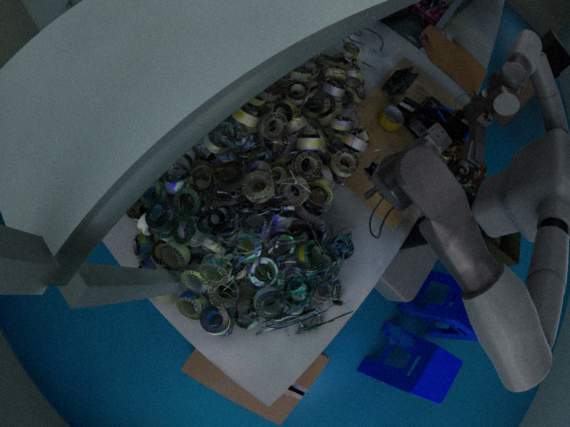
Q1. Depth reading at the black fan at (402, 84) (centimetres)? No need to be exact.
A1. ~83 cm

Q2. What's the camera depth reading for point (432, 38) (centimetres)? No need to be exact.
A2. ~108 cm

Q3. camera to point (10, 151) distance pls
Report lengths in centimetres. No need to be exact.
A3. ~17 cm

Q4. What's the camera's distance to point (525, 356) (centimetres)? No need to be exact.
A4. ~18 cm

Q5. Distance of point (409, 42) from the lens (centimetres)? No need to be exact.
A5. ~106 cm

